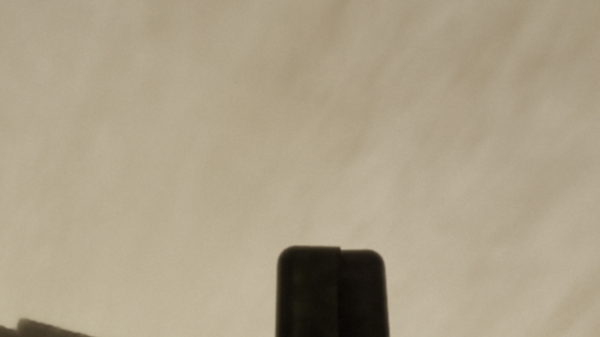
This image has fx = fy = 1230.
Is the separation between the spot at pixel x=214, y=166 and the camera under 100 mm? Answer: no
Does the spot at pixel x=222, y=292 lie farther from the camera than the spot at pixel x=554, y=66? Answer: yes
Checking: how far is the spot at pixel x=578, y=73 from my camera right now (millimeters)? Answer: about 243 mm
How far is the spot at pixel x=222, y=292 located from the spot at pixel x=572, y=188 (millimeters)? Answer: about 85 mm
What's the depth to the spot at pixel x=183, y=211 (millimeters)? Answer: about 273 mm
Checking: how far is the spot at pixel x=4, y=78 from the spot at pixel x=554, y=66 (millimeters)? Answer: about 110 mm
